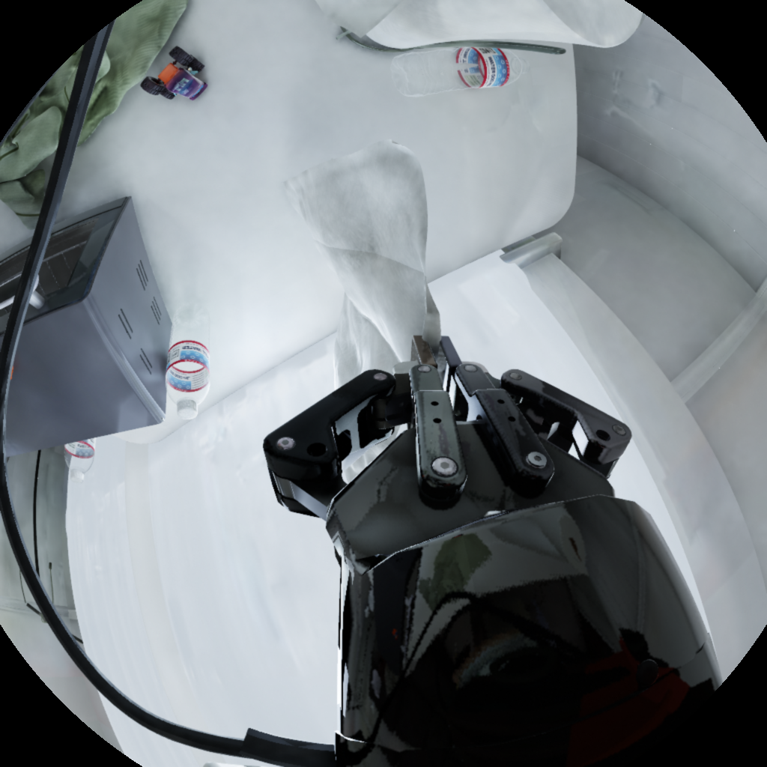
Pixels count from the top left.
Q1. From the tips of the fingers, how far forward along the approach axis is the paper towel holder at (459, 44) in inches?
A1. 6.3 in.

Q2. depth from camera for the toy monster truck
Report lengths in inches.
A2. 6.4 in.

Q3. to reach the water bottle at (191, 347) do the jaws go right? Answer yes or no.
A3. No.

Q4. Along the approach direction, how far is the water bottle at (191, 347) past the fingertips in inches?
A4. 7.3 in.

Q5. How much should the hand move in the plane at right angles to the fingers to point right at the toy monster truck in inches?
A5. Left: 8.4 in and up: 9.3 in.

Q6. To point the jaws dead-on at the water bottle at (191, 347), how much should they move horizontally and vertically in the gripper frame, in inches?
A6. Left: 11.0 in and down: 2.9 in.

